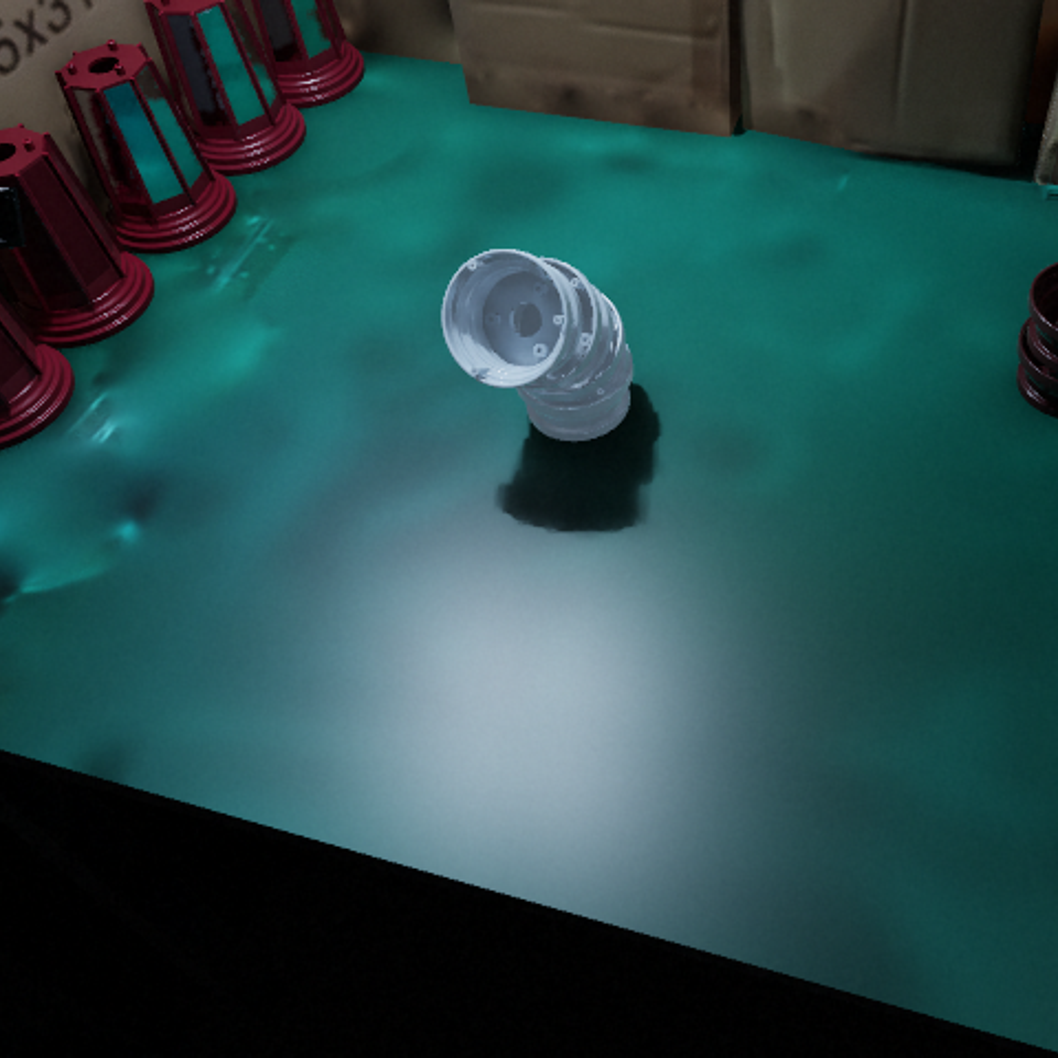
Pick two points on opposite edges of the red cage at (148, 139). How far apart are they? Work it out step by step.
Real size: about 5.7 cm
Edge pixels: (96, 173), (182, 118)
Apparent size = sqrt((182 - 96)^2 + (173 - 118)^2) = 102 px
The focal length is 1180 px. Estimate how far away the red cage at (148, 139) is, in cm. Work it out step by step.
Depth = focal length * real size / apparent size = 1180 * 5.7 / 102 = 65.9 cm
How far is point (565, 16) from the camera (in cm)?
70.8
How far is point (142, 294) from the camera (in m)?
0.66
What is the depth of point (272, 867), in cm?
121.0
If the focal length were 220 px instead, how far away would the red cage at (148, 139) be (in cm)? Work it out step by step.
Depth = focal length * real size / apparent size = 220 * 5.7 / 102 = 12.3 cm
